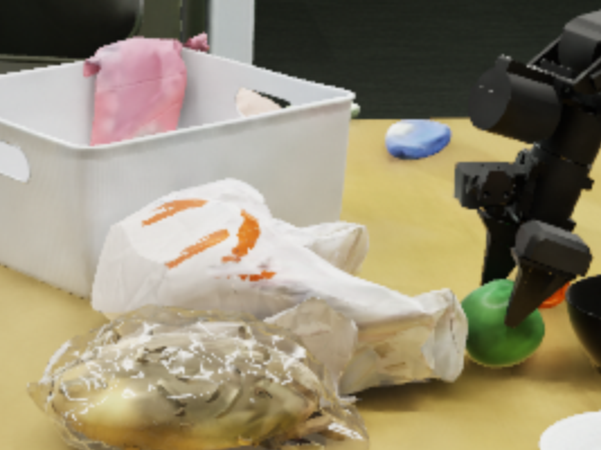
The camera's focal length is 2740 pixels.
Looking through the camera, the point at (x=12, y=430) is about 2.30 metres away.
The distance between the lens and the crumpled clear bag @ (x=165, y=390) is 2.19 metres.
The distance separating the crumpled clear bag @ (x=165, y=390) and the point at (x=203, y=172) is roughly 0.53 metres.
The camera sees the point at (x=232, y=68) at a depth of 2.95 metres.
